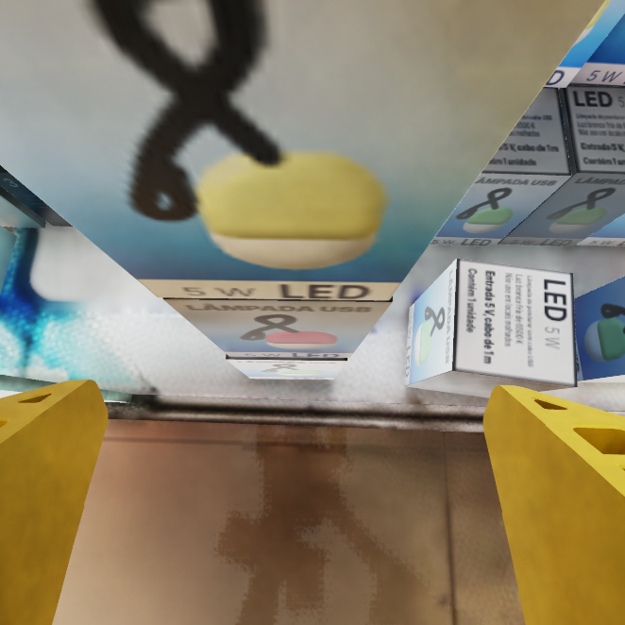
Give the depth of the led bulb box at (602,173) relative to the camera. [centimetres]
=> 22.5
distance from camera to pixel (420,504)? [centimetres]
=> 35.4
How far from the camera would you say pixel (289,563) is? [centimetres]
=> 34.0
Judging from the image, how far is the led bulb box at (602,173) from pixel (53,502)? [centimetres]
=> 28.4
From the camera, how far is pixel (96,608)? [centimetres]
=> 32.7
Identify whichever of pixel (152,243) and pixel (440,507) lies farther from the camera.
=> pixel (440,507)
